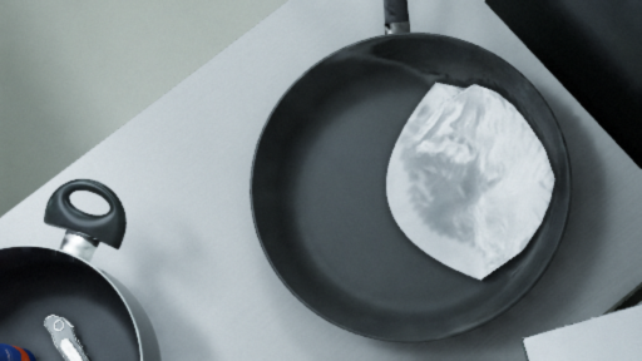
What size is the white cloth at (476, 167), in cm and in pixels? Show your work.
Actual size ~ 16.9 cm
Edge pixels: (422, 249), (516, 109)
Size in the image = sqrt((516 - 422)**2 + (249 - 109)**2) = 169 px
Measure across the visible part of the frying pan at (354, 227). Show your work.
Actual size ~ 31.1 cm
Edge pixels: (298, 300), (523, 75)
Size in the image = sqrt((523 - 298)**2 + (300 - 75)**2) = 318 px
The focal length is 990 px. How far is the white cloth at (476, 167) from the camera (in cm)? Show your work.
Distance = focal length * actual size / size in the image = 990 * 16.9 / 169 = 99.0 cm
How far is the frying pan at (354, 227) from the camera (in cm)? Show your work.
Distance = focal length * actual size / size in the image = 990 * 31.1 / 318 = 96.8 cm
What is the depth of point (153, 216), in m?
1.037
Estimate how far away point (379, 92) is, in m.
1.036
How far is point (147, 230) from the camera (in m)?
1.034
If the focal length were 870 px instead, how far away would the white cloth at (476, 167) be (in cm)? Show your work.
Distance = focal length * actual size / size in the image = 870 * 16.9 / 169 = 87.0 cm
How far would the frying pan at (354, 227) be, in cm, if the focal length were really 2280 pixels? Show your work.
Distance = focal length * actual size / size in the image = 2280 * 31.1 / 318 = 223.0 cm
